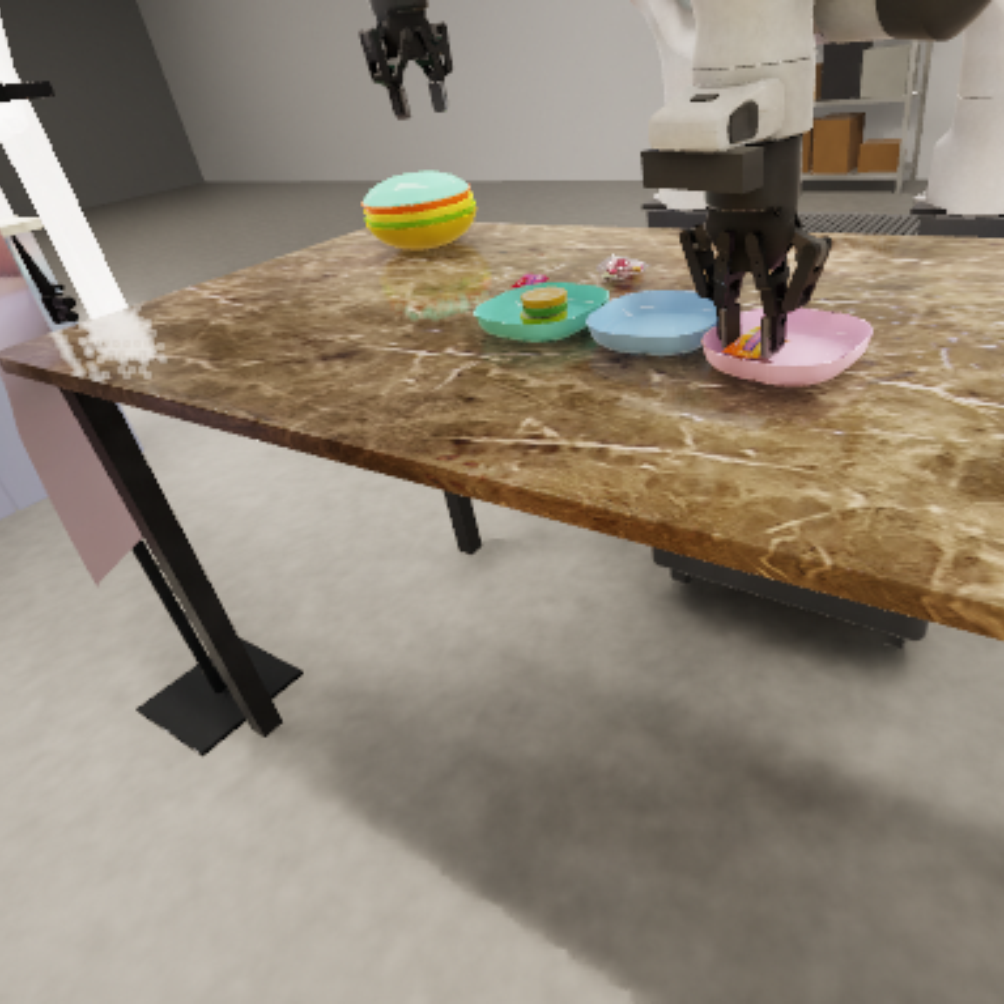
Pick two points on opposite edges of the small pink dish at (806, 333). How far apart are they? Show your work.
True span ~ 14.4 cm
Opposite edges: (716, 366), (872, 332)
Span in the image = sqrt((872 - 716)**2 + (366 - 332)**2) = 160 px
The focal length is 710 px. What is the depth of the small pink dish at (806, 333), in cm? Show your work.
Depth = focal length * true span / span in the image = 710 * 14.4 / 160 = 63.9 cm
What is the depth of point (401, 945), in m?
0.96
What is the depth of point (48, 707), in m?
1.41
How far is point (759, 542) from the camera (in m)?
0.42
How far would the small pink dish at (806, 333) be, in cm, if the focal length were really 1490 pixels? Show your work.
Depth = focal length * true span / span in the image = 1490 * 14.4 / 160 = 134.1 cm
